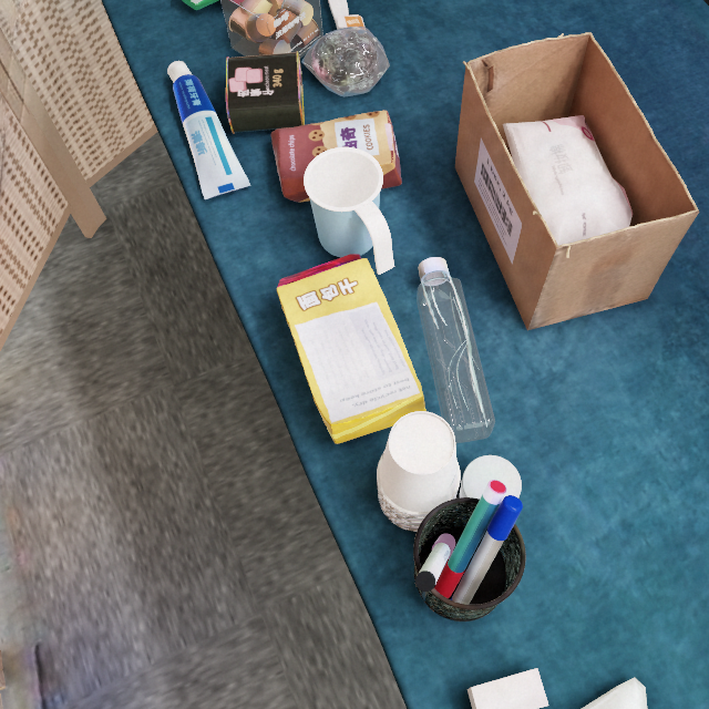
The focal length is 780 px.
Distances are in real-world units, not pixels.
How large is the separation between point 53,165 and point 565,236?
119.3 centimetres

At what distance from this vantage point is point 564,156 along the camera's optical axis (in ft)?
2.579

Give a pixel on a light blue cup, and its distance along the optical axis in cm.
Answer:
(330,181), 83.5 cm

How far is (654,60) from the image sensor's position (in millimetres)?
973

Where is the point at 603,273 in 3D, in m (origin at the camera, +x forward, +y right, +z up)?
(0.746, 0.237, 0.078)

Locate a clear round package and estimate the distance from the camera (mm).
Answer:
(341,72), 934 mm

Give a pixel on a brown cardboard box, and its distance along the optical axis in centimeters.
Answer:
[620,133], 77.8 centimeters

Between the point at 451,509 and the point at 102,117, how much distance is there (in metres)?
1.327

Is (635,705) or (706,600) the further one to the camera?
(706,600)

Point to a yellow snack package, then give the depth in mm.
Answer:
(336, 309), 766 mm

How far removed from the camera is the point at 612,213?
76.1 centimetres

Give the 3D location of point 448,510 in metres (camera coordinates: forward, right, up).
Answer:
(0.663, 0.079, -0.132)

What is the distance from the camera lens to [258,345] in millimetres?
822

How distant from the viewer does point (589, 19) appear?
1008 millimetres

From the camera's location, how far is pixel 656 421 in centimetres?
76.7

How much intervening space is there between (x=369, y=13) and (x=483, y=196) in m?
0.359

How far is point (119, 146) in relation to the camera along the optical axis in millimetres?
1744

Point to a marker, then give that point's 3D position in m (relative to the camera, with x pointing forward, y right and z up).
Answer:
[483, 558], at (0.645, 0.106, -0.168)

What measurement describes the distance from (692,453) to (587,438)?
9.9 cm

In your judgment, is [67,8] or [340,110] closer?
[340,110]

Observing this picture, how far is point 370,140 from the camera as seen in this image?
2.893ft

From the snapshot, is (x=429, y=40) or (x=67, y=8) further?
(x=67, y=8)
